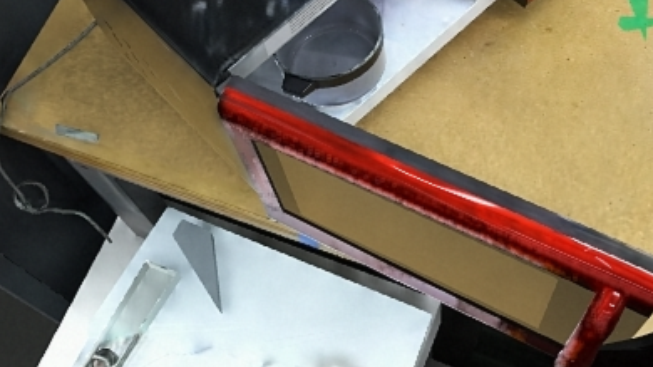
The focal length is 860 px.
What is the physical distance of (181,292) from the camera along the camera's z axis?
1.228m

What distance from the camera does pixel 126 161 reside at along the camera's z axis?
1.037m

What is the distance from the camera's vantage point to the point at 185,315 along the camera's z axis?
121.3 cm

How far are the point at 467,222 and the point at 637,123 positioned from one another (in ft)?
1.345

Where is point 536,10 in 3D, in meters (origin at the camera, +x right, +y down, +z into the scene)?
(0.254, -0.209, 1.054)

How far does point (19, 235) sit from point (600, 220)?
83.8 centimetres

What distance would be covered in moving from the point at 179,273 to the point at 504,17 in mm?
575

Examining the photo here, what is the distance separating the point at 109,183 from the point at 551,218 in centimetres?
72.5

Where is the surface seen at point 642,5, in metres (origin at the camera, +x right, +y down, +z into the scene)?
(0.375, -0.211, 1.038)

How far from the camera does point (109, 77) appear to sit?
1091 mm

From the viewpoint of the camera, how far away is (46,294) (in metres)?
1.393

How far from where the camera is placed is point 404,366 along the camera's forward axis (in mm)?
1149

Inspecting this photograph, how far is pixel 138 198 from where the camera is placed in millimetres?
1247

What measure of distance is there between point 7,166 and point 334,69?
0.526 metres

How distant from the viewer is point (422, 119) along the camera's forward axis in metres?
1.011

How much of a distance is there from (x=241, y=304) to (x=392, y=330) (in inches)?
8.48

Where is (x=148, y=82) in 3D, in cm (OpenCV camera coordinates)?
(-22.6, -12.7, 108.1)

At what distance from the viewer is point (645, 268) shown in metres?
0.619
